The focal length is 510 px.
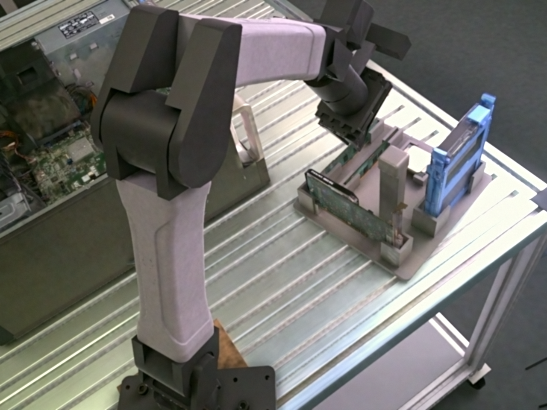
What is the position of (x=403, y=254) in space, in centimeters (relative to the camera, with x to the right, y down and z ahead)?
(17.2, 6.6, 67.4)

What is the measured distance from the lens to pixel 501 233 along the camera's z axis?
2.318 ft

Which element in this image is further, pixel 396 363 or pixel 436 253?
pixel 396 363

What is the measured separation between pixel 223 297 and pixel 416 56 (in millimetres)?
1774

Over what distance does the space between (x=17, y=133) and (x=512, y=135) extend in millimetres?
1623

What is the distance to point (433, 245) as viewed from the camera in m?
0.703

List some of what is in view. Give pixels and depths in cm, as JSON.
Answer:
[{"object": "hard drive", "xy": [466, 143], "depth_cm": 62.4}, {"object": "ram stick", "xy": [381, 149], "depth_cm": 79.1}, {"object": "gpu", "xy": [332, 193], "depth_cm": 69.1}]

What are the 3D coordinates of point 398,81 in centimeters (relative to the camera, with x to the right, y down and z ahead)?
(22.3, -22.2, 91.2)

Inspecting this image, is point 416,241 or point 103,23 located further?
point 103,23

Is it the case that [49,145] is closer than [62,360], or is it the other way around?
[62,360]

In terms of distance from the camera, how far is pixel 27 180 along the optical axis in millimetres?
872

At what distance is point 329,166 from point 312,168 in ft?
0.183

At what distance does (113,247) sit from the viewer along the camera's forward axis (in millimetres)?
719

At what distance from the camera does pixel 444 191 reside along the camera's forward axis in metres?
0.658

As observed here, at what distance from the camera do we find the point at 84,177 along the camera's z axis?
2.836 ft

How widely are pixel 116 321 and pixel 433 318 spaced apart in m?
0.920

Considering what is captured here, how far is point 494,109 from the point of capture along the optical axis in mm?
1925

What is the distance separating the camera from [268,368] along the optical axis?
0.631 meters
